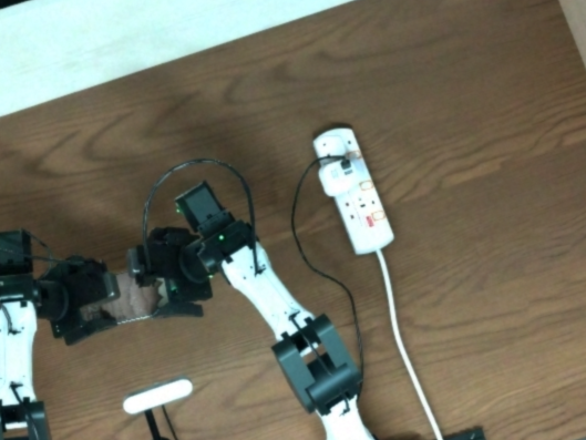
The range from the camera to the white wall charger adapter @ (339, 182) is 4.41 metres.
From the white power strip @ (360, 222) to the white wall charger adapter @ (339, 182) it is 0.07 metres.
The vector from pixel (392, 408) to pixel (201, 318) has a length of 0.34 metres.
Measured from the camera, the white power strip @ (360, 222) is 4.42 metres away.
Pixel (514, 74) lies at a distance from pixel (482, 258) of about 0.31 metres.
